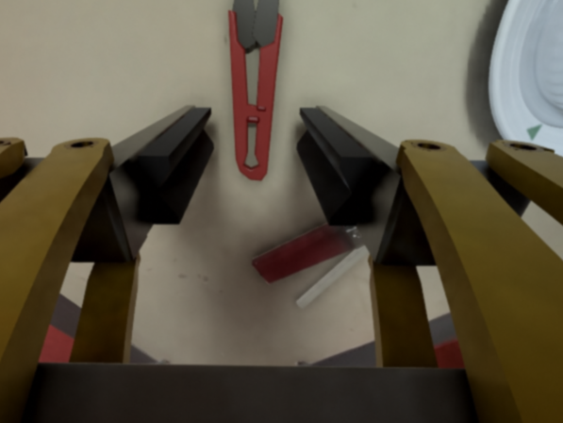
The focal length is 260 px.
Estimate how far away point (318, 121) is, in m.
0.096
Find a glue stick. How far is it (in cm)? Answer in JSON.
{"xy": [361, 253], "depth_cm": 17.3}
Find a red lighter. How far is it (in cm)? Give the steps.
Pixel: (269, 264)
Edges: (300, 236), (312, 266)
Apparent size = sqrt((312 - 300)^2 + (266 - 236)^2) = 32 px
Physical size ≈ 2.2 cm
Depth = focal length * physical size / apparent size = 260 * 2.2 / 32 = 17.9 cm
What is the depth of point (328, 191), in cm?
7.8
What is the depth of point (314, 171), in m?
0.094
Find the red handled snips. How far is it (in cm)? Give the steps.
Pixel: (250, 21)
Edges: (231, 75), (276, 75)
Apparent size = 276 - 231 = 45 px
Physical size ≈ 2.2 cm
Depth = focal length * physical size / apparent size = 260 * 2.2 / 45 = 12.7 cm
